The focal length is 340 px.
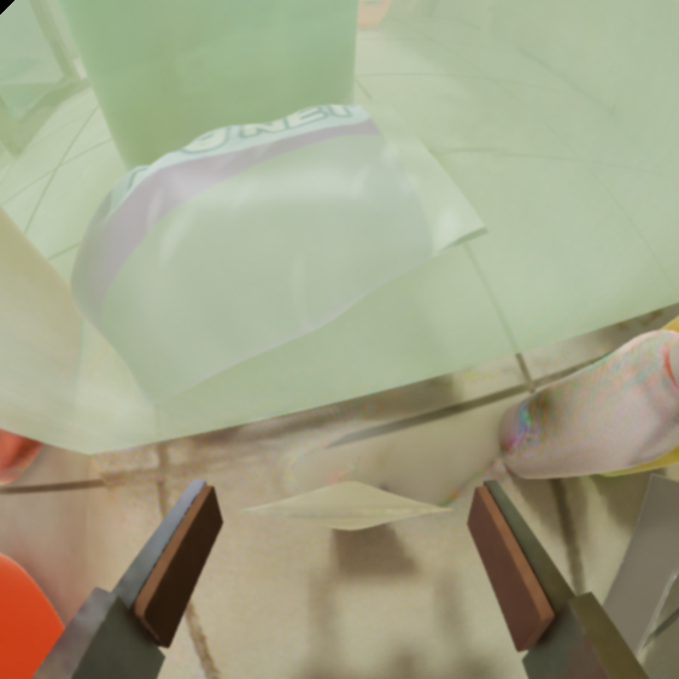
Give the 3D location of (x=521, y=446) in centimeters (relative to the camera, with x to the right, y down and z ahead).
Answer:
(11.7, 6.8, 18.7)

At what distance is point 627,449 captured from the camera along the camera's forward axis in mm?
104

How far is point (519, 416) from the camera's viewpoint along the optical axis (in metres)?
0.196

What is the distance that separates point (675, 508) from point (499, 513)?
265 millimetres

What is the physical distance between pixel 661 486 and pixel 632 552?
6.4 cm

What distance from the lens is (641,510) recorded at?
0.185 metres

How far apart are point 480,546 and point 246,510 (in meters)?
0.065

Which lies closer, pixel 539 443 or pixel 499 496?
pixel 499 496

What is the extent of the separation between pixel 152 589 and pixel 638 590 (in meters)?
0.320

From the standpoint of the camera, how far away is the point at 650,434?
3.62 inches

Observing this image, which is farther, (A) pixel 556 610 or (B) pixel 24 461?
(B) pixel 24 461

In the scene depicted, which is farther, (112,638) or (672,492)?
(672,492)

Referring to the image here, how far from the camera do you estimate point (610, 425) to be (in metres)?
0.115

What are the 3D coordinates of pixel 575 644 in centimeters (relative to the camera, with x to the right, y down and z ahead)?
(3.9, 5.0, 2.9)

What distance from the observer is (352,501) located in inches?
3.78

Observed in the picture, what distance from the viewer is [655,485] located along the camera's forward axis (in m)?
0.185

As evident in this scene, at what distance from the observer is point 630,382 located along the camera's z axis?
0.349ft
